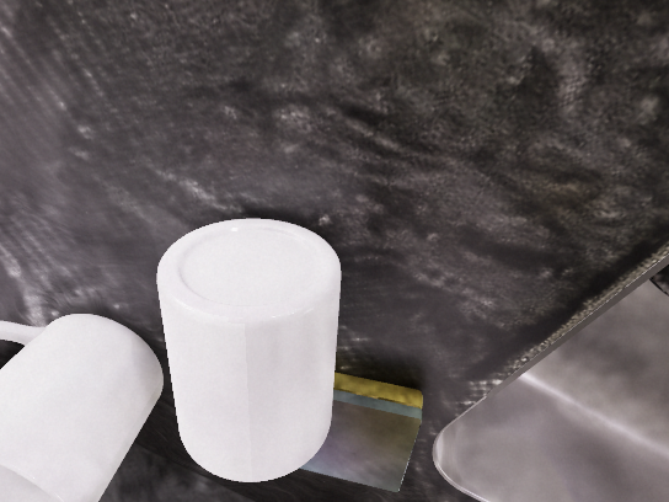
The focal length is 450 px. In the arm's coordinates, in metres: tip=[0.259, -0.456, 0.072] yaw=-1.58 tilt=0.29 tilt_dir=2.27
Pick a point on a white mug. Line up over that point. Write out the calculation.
White mug: at (266, 385)
Where the gripper would land: (352, 277)
Gap right in the image ≈ -0.020 m
Gap up in the image ≈ -0.002 m
Image right, in the arm's axes = (cos(yaw), sin(yaw)) = (cos(-1.58), sin(-1.58)) = (-0.009, -1.000)
Image up, in the arm's axes = (-sin(yaw), cos(yaw)) = (1.000, -0.009)
Move = gap right * image right + gap up * image up = -0.020 * (-0.009, -1.000) + (-0.002) * (1.000, -0.009) = (-0.002, 0.020) m
New position = tip + move = (0.259, -0.456) + (-0.002, 0.020) = (0.257, -0.436) m
Length of the move = sqrt((-0.002)^2 + 0.020^2) = 0.02010 m
Lined up before the move (within 0.02 m)? 0.02010 >= 0.02, so no
